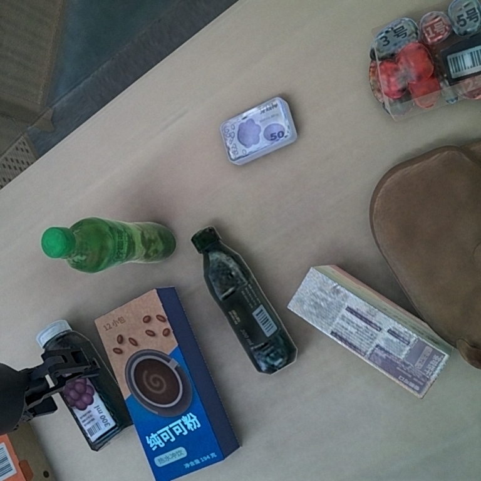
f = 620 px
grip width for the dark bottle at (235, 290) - 5.0 cm
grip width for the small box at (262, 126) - 5.3 cm
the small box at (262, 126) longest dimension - 8.4 cm
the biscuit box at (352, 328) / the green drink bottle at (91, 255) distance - 26.8 cm
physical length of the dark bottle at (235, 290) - 16.0 cm
